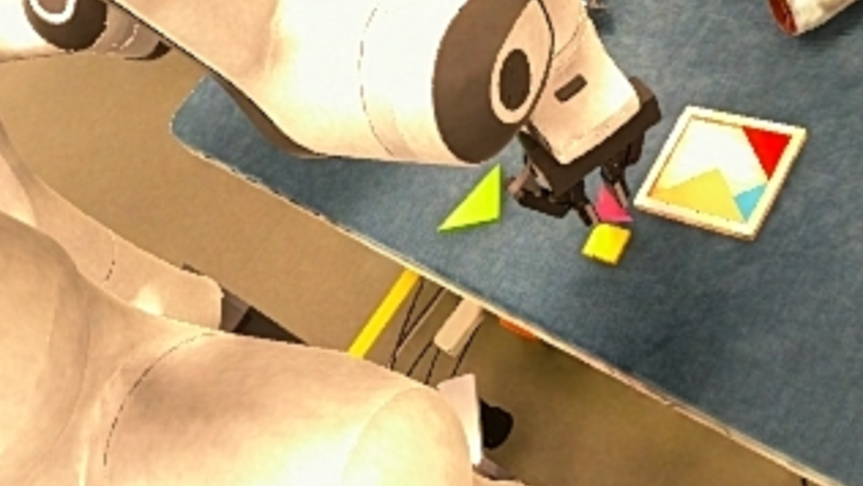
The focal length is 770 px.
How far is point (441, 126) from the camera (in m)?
0.405
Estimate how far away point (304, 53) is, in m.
0.426
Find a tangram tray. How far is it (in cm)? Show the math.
Position in the image: (711, 129)
Edge pixels: (660, 151), (780, 186)
Apparent span = sqrt((780 - 660)**2 + (186 - 151)**2) = 125 px
Physical span ~ 11.8 cm
Depth = focal length * physical span / apparent span = 770 * 11.8 / 125 = 72.7 cm
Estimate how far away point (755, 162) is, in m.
0.700
